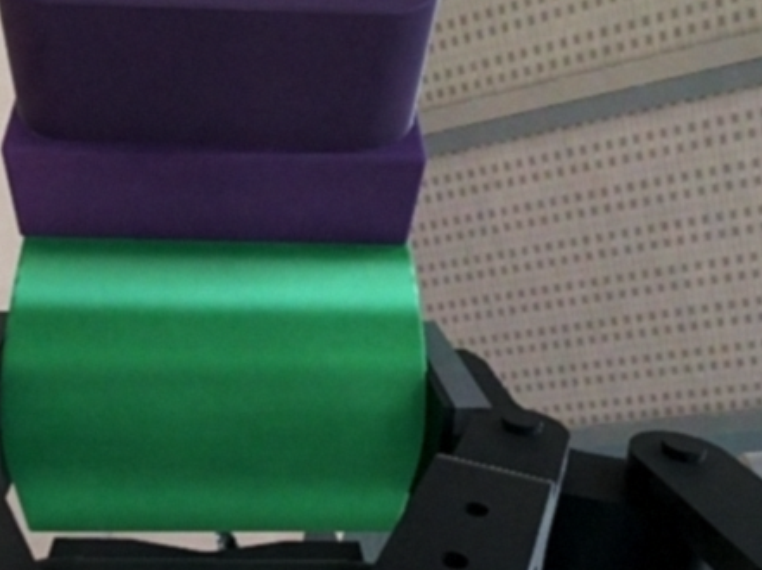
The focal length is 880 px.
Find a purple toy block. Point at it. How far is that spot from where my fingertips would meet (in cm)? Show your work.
Where the fingertips would meet: pixel (215, 370), depth ≈ 15.4 cm
Purple toy block: pixel (120, 50), depth ≈ 11.6 cm
Ahead = object depth - fingertip depth = 11.6 - 15.4 = -3.8 cm
Right of the fingertips ≈ -1.1 cm
Down from the fingertips ≈ -4.6 cm
Straight-line distance = sqrt(ahead^2 + right^2 + down^2) = sqrt((-3.8)^2 + (-1.1)^2 + (-4.6)^2) = 6.1 cm
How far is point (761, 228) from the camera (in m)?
1.174
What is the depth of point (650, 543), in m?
0.104
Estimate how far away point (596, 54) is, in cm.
116.2
